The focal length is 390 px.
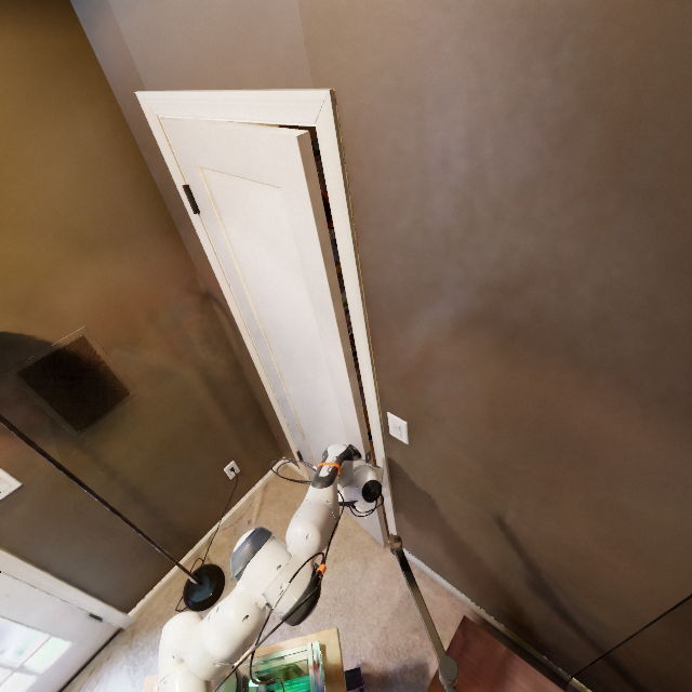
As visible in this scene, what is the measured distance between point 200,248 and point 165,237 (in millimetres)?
139

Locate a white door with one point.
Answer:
[252, 212]

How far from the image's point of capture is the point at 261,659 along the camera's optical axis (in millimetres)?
1175

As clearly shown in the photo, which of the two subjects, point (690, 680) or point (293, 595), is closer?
point (293, 595)

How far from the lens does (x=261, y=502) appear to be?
2.39m

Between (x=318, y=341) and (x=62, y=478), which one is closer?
(x=318, y=341)

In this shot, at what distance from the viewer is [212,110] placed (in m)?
0.91

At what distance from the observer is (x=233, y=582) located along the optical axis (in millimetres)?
2079

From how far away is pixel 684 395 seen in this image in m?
0.59

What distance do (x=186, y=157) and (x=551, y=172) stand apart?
978 mm

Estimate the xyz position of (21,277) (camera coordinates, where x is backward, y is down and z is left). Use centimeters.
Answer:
(-116.0, -20.4, 96.7)

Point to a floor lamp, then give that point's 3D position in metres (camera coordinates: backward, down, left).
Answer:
[213, 587], at (-2.034, 1.262, 0.692)

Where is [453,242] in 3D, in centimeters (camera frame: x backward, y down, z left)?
(-70.2, -18.6, -19.4)

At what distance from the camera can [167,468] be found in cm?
183.7

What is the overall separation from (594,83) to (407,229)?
0.36 m

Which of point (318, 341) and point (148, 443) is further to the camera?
point (148, 443)

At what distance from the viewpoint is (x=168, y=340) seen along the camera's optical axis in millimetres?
1601

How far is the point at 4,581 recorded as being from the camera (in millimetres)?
1442

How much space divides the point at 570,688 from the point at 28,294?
247.3 cm
